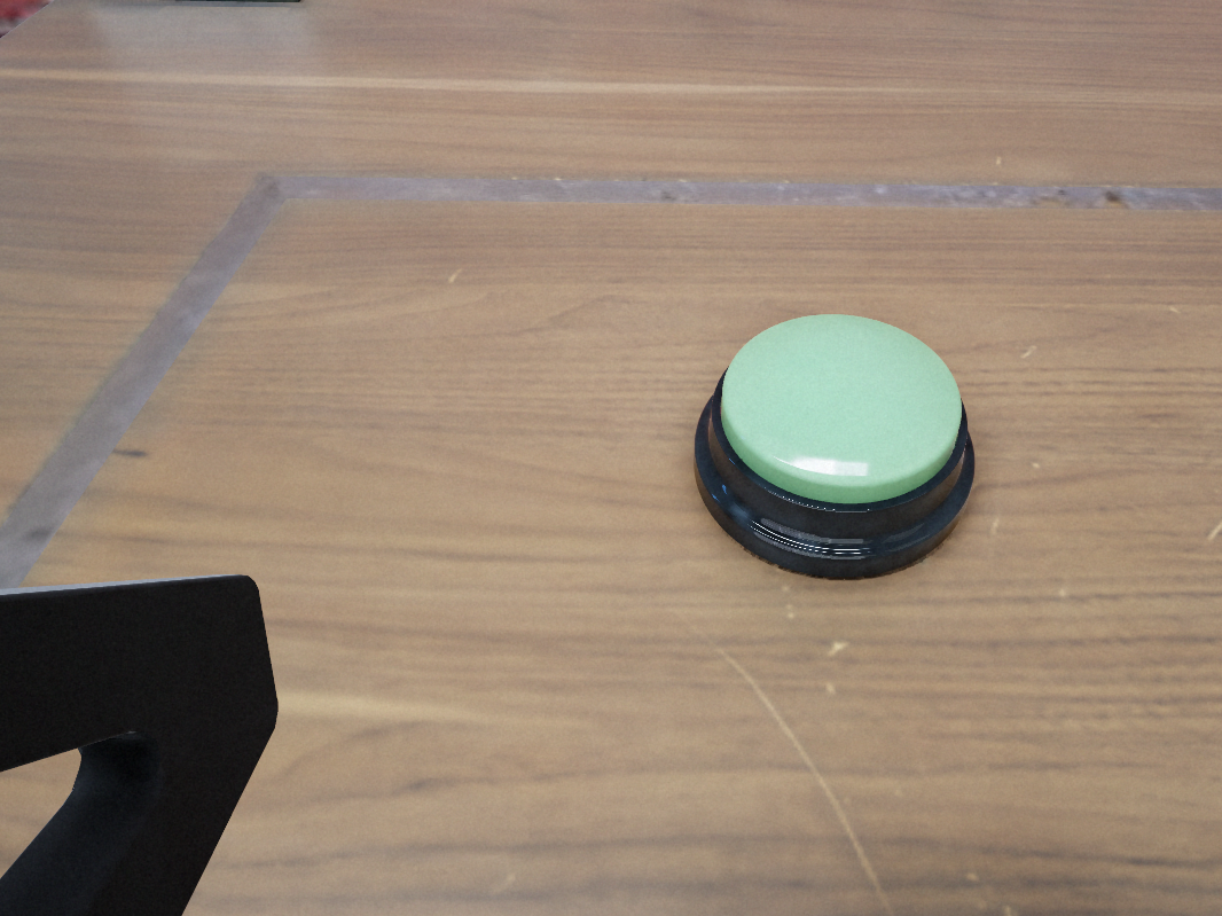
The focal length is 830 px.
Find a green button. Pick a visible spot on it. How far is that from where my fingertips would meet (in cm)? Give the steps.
Where the fingertips would meet: at (779, 645), depth ≈ 7.3 cm
Green button: at (832, 393), depth ≈ 23.2 cm
Ahead = object depth − fingertip depth = 23.2 − 7.3 = 15.9 cm
Right of the fingertips ≈ 2.6 cm
Down from the fingertips ≈ -3.5 cm
Straight-line distance = √(ahead² + right² + down²) = √(15.9² + 2.6² + (-3.5)²) = 16.5 cm
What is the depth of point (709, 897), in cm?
18.9
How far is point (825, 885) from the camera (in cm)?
19.0
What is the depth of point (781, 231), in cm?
35.5
